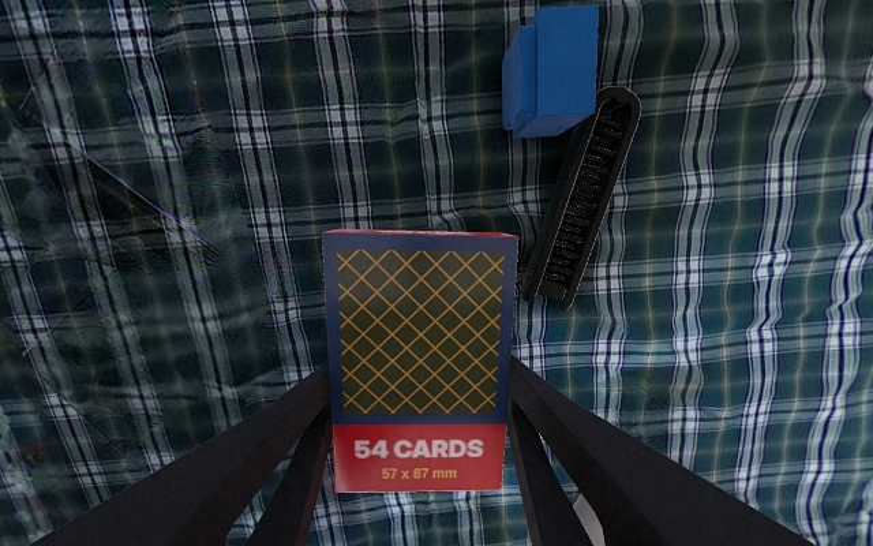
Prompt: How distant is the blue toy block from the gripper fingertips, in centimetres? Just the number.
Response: 10.7

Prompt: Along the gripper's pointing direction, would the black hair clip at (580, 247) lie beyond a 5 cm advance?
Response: no

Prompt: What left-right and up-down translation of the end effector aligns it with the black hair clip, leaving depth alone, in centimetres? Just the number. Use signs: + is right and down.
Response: 6.9, -3.3

